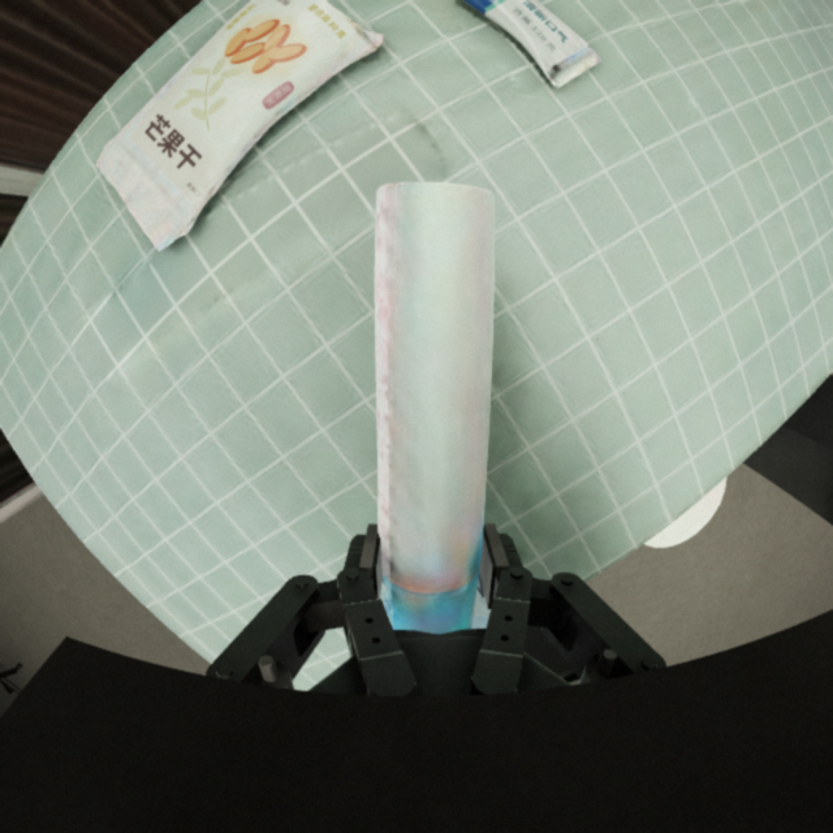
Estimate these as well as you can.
Relative to my gripper, is the white snack bag located at <178, 137> on the left or the right?
=> Left.
Teleop check — nudging the hand 0.2 m forward, would it still be short of the white snack bag located at <178, 137>? (Y/N)
=> N.
